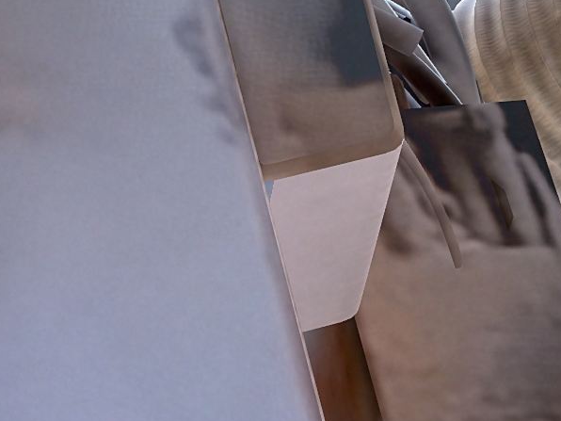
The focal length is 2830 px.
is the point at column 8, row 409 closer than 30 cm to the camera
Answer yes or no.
no
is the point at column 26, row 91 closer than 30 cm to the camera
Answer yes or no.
no
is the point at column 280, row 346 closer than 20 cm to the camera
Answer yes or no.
no
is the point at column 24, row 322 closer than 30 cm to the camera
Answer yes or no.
no
